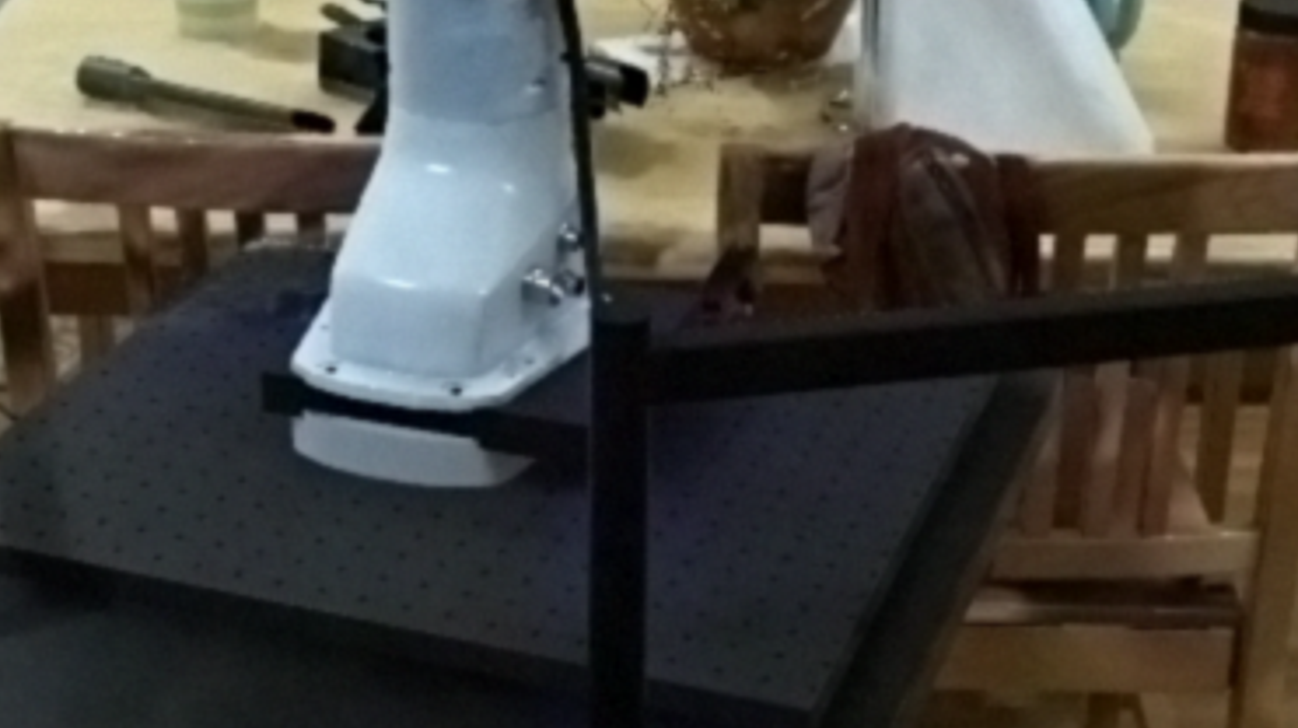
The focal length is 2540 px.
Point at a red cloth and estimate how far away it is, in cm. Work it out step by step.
Pixel: (911, 253)
Edge pixels: (808, 225), (1034, 204)
Size in pixels = √((1034 − 808)² + (225 − 204)²) = 227 px
Actual size ≈ 16.1 cm
Depth = focal length × actual size / size in pixels = 2540 × 16.1 / 227 = 180.1 cm
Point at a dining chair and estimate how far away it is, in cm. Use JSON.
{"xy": [1093, 575], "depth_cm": 199.2}
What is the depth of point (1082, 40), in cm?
209.9
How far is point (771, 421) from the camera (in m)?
1.561
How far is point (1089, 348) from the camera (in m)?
1.173
